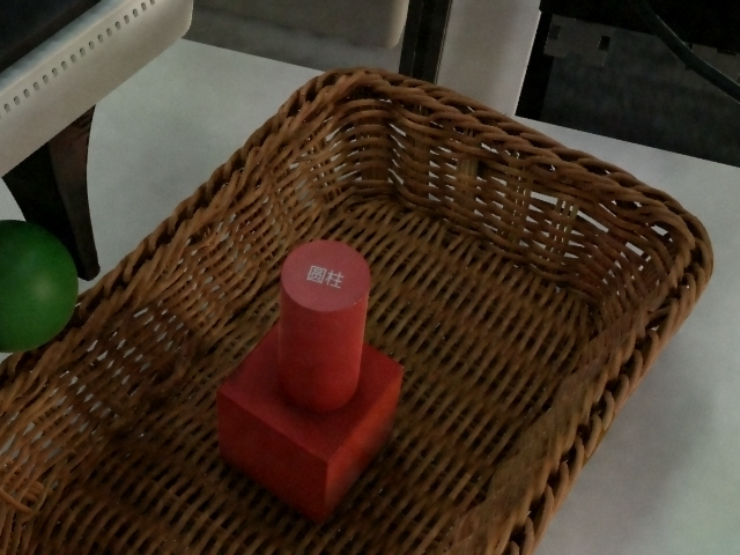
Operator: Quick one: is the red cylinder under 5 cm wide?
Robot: yes
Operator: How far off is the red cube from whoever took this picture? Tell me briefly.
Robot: 40.3 cm from the camera.
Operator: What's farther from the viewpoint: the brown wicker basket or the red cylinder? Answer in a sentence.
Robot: The brown wicker basket lies farther out.
